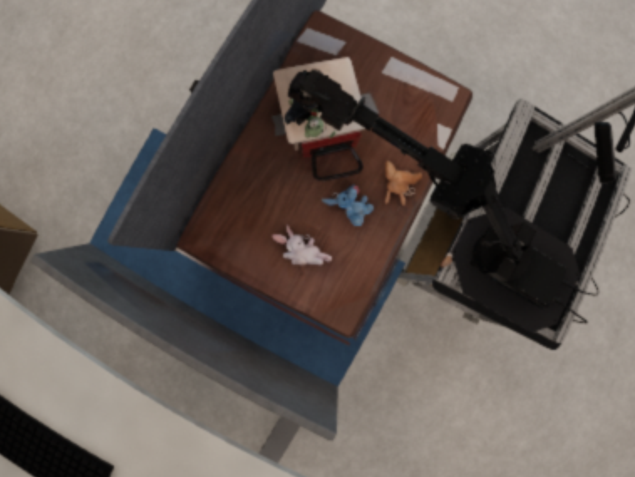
Question: Could you estimate how far the blue stuffed elephant toy at (357, 208) is from the camera?
a. 187.5 cm
b. 350.8 cm
c. 100.2 cm
Answer: c

Question: is the point at (466, 186) nearer to camera compared to the red drawer at (314, 151)
a. No
b. Yes
Answer: b

Question: The red drawer at (314, 151) is how far from the blue stuffed elephant toy at (357, 208)?
a. 8.5 cm
b. 14.0 cm
Answer: b

Question: What's the camera depth reading for the pink stuffed toy at (310, 253)?
a. 99.2 cm
b. 38.2 cm
c. 61.5 cm
Answer: a

Question: Which one is farther, camera-wise: the point at (27, 255) or the point at (585, 189)?
a. the point at (585, 189)
b. the point at (27, 255)
Answer: b

